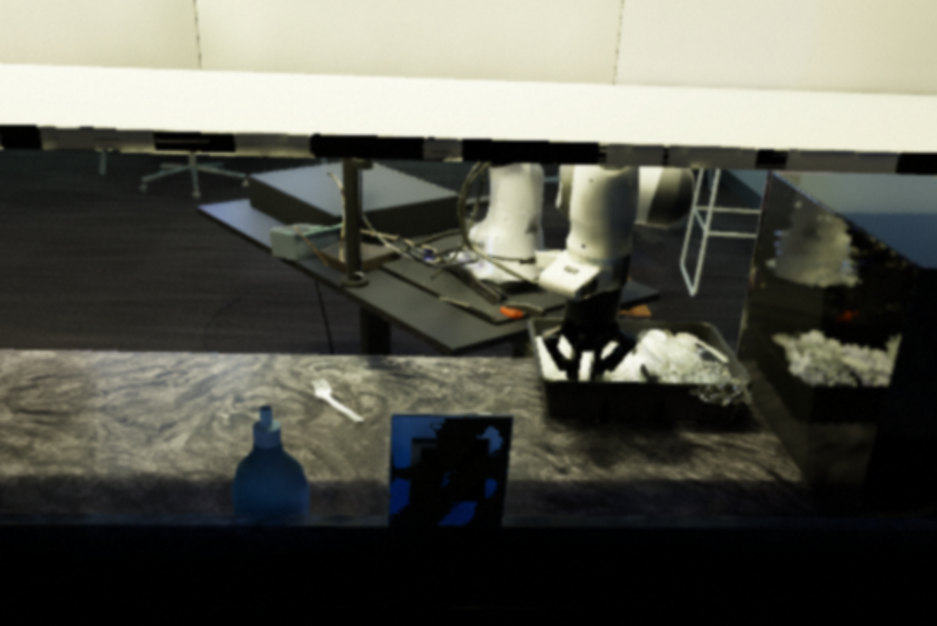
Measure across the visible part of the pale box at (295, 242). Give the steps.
True span ~ 15.9 cm
Opposite edges: (270, 242), (339, 242)
Apparent span = 339 - 270 = 69 px
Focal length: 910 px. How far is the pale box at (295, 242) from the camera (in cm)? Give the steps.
Depth = focal length * true span / apparent span = 910 * 15.9 / 69 = 209.7 cm
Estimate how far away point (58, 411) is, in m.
1.295
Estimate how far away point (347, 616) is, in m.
0.947
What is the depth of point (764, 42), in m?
1.034
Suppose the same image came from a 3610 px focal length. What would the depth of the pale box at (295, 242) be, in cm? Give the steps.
Depth = focal length * true span / apparent span = 3610 * 15.9 / 69 = 831.9 cm
